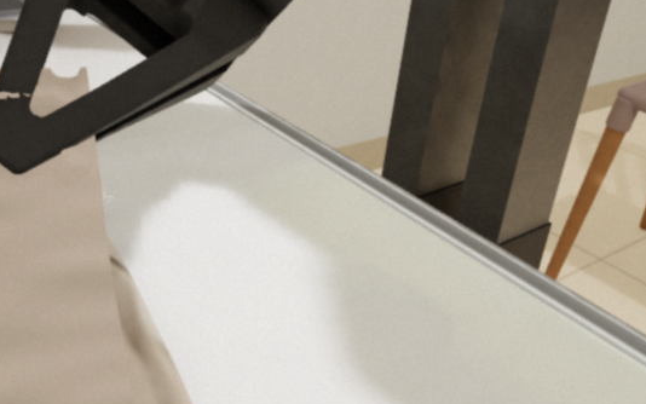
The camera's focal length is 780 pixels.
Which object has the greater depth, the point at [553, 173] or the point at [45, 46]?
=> the point at [553, 173]
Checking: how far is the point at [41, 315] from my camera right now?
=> approx. 191 mm
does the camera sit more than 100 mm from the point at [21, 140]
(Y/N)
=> Y
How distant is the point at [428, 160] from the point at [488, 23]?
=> approx. 135 mm
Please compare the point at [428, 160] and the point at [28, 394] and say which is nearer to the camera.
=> the point at [28, 394]
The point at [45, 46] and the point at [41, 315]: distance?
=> approx. 70 mm
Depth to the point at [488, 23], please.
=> approx. 712 mm
